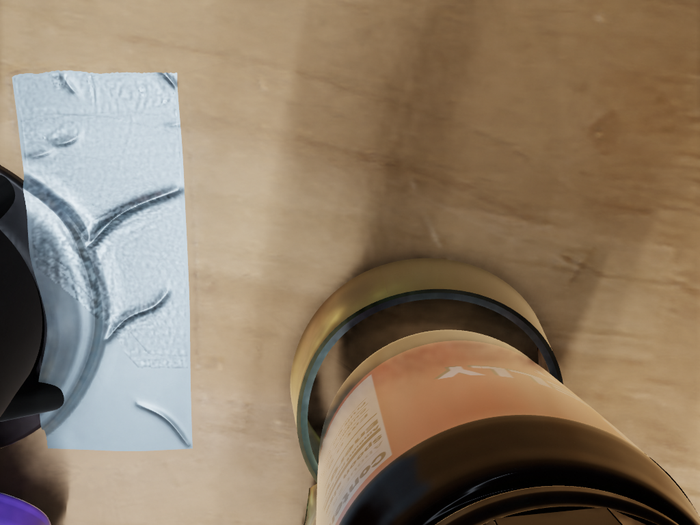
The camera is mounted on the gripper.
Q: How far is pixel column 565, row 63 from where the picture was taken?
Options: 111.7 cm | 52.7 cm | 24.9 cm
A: 24.9 cm
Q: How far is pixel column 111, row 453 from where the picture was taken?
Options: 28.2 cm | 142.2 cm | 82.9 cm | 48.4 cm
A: 28.2 cm
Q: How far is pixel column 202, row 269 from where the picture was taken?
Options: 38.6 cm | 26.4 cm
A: 26.4 cm
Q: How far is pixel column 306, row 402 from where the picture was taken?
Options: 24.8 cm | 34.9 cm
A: 24.8 cm
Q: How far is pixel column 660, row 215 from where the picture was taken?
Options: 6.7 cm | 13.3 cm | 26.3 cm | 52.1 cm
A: 26.3 cm
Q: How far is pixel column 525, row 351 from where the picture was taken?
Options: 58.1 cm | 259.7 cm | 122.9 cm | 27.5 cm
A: 27.5 cm
